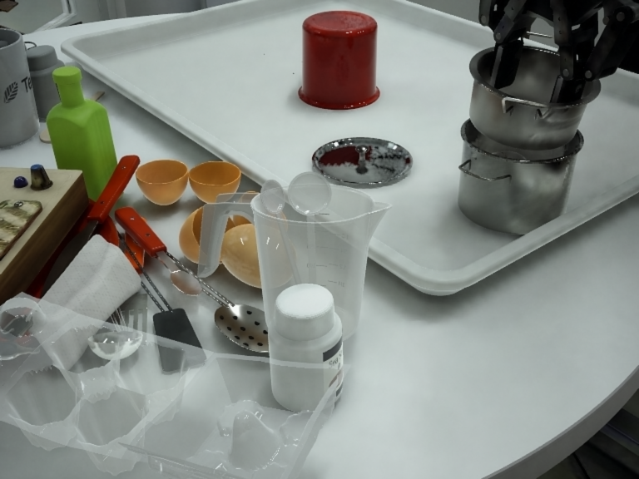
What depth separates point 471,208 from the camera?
2.083 ft

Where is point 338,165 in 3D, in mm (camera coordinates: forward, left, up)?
(724, -17, 68)

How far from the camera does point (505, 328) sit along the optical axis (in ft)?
1.76

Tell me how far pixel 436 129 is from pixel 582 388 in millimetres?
370

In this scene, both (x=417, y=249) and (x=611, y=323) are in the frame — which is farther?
(x=417, y=249)

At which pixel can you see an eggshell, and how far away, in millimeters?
(156, 179), 689 millimeters

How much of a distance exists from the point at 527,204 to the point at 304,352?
0.26 meters

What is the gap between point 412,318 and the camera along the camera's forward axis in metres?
0.55

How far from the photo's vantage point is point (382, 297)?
56.8cm

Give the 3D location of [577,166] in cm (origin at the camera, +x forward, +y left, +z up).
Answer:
(72.2, -23.9, 6.7)

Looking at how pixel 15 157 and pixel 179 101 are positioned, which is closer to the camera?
pixel 15 157

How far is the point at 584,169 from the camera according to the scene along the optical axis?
2.355ft

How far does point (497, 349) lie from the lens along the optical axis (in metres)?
0.52

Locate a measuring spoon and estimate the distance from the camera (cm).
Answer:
(274, 207), 52.0 cm

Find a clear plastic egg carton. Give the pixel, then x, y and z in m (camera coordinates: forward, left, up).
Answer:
(117, 372), at (0.454, 0.117, -0.078)

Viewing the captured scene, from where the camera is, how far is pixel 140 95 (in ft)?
2.65

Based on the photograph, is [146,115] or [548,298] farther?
[146,115]

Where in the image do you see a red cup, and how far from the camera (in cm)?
(352, 82), 82.4 cm

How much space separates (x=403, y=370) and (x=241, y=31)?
2.238 ft

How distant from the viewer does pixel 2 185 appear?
60.8cm

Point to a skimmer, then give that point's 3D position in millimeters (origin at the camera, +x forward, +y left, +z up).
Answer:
[251, 323], at (541, 47, -58)

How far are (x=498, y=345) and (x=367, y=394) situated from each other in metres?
0.10
